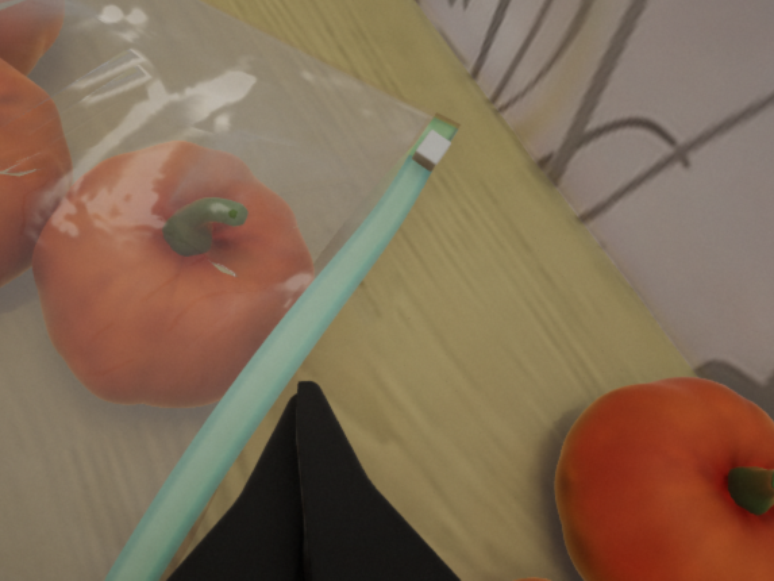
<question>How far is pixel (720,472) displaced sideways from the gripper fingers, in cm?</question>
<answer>To line the gripper up with pixel (720,472), it needs to move 12.5 cm to the right.</answer>
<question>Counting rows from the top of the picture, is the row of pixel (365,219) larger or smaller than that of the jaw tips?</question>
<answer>The row number is smaller for pixel (365,219).</answer>
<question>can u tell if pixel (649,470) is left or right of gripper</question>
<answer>The side of the gripper that pixel (649,470) is on is the right.</answer>
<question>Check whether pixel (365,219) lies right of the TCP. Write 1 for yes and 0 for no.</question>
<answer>1</answer>
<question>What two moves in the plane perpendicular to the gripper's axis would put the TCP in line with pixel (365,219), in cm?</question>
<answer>The sideways and vertical offset from the gripper's axis to pixel (365,219) is 1.9 cm to the right and 2.0 cm down.</answer>
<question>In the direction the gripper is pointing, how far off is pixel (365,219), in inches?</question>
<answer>The along-axis distance from the fingertips to pixel (365,219) works out to 4.3 in.</answer>
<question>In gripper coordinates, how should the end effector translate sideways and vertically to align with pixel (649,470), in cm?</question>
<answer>The in-plane displacement from the gripper axis to pixel (649,470) amounts to 10.0 cm to the right and 7.5 cm down.</answer>
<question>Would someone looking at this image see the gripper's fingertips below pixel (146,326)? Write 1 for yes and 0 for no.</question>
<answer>1.</answer>
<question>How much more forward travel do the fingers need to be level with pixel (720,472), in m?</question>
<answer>Projected onto the approach axis, the distance from the fingertips to pixel (720,472) comes to 0.053 m.</answer>
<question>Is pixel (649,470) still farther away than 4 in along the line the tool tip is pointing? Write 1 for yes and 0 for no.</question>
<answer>0</answer>
